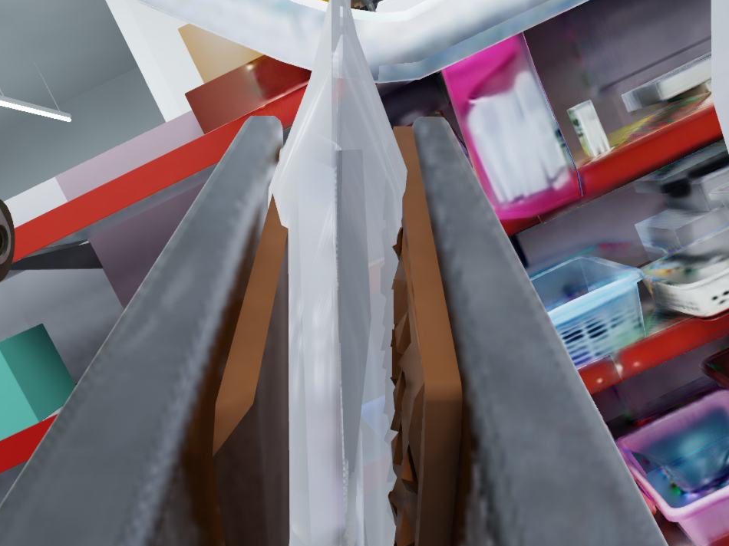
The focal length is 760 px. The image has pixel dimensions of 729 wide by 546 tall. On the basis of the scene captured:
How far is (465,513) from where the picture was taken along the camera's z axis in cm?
3.9

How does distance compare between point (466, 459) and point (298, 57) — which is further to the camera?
point (298, 57)

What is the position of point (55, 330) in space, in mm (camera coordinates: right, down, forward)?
(-735, 138, 1796)

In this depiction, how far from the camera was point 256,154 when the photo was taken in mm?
70

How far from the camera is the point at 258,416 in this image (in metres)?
0.04

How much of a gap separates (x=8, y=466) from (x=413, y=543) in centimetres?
146.0

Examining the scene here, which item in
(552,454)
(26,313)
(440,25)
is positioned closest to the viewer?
(552,454)

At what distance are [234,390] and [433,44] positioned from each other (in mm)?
53

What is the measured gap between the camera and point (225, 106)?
4.555ft

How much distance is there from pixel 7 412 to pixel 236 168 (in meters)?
1.43

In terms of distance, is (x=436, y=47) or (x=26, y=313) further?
(x=26, y=313)

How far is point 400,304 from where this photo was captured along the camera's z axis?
0.05 metres

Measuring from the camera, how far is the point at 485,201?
0.201 ft

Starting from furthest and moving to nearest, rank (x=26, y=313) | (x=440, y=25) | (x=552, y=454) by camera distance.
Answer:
(x=26, y=313)
(x=440, y=25)
(x=552, y=454)

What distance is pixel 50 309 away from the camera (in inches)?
70.46

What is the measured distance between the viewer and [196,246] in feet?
0.17

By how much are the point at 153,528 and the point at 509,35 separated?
0.224 ft

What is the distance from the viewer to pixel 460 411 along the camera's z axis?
4.0 centimetres

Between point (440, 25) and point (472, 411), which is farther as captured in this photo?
point (440, 25)

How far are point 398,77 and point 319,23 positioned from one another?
0.034ft

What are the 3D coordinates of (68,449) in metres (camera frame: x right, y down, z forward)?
(-0.014, 0.008, 0.035)

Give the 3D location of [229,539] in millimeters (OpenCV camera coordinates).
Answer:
(-8, 15, 43)
